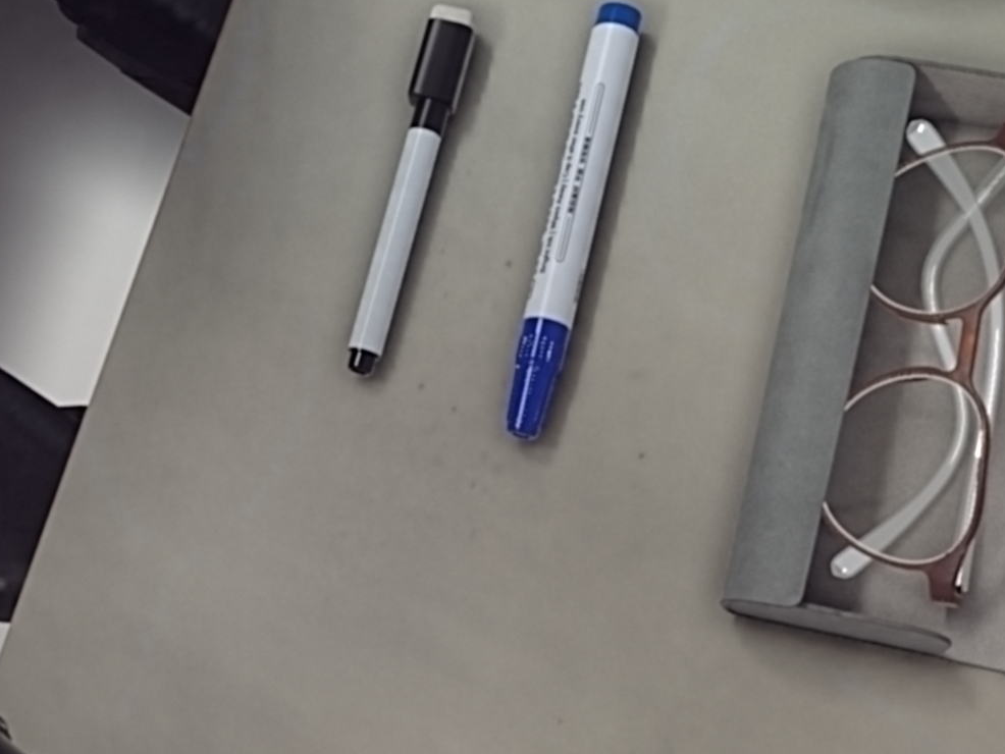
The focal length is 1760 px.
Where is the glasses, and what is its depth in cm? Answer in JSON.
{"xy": [931, 501], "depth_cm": 45.7}
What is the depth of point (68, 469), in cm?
49.9
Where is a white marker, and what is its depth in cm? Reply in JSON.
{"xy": [604, 96], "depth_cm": 49.5}
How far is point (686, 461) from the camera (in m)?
0.485
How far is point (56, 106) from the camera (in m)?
1.385
